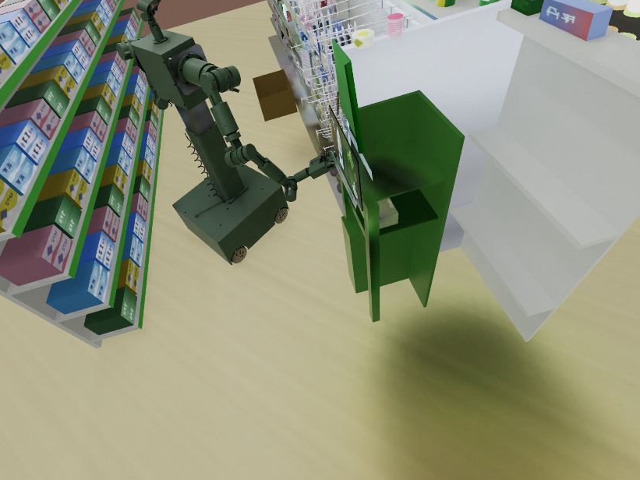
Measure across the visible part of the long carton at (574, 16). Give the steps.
Physical size ~ 17.6 cm
Edge pixels: (542, 7), (607, 26)
Size in pixels = sqrt((607 - 542)**2 + (26 - 7)**2) = 68 px
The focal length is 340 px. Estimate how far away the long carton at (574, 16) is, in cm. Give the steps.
Distance from the camera = focal length * physical size / size in pixels = 340 * 17.6 / 68 = 88.0 cm
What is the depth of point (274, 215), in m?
2.350
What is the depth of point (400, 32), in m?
1.044
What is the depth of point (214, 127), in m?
1.917
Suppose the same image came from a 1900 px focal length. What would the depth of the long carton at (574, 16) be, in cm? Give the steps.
Distance from the camera = focal length * physical size / size in pixels = 1900 * 17.6 / 68 = 491.8 cm
